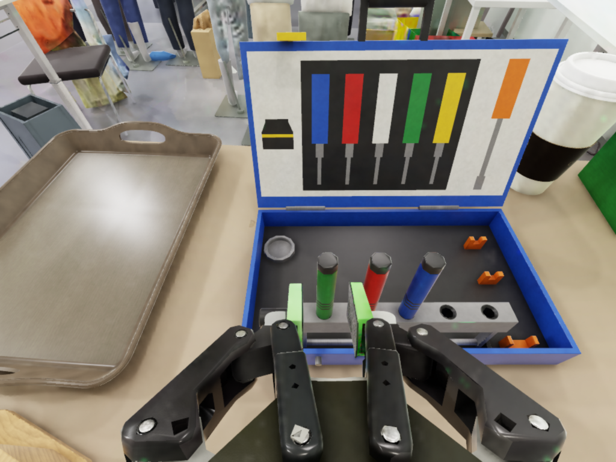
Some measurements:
The red screwdriver near (381, 271) is at a depth of 18.9 cm.
From the camera, the brown tray near (77, 270) is more distant than the green screwdriver near (331, 261) by 17.9 cm.
The surface at (184, 454) has a depth from the camera of 8.8 cm.
Looking at the surface at (266, 400) and the surface at (493, 405), the one further back is the surface at (266, 400).
Between the surface at (215, 381) and the surface at (332, 189), the one lying at greater depth is the surface at (332, 189).
The distance between the lens and the surface at (195, 412) is 9.6 cm.
